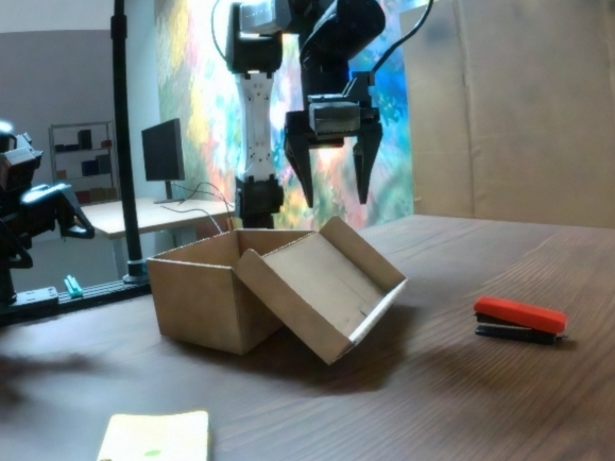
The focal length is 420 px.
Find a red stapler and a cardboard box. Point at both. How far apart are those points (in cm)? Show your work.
Red stapler: pixel (544, 331), depth ~ 35.0 cm
Cardboard box: pixel (220, 301), depth ~ 42.3 cm
Difference across the image ~ 33.0 cm
Depth difference = 42.3 - 35.0 = 7.3 cm
Total distance = sqrt(difference across the image**2 + depth difference**2) = sqrt(33.0**2 + 7.3**2) = 33.8 cm
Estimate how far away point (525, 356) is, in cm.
33.7
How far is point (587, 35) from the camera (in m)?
0.71
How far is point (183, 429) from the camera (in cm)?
27.3
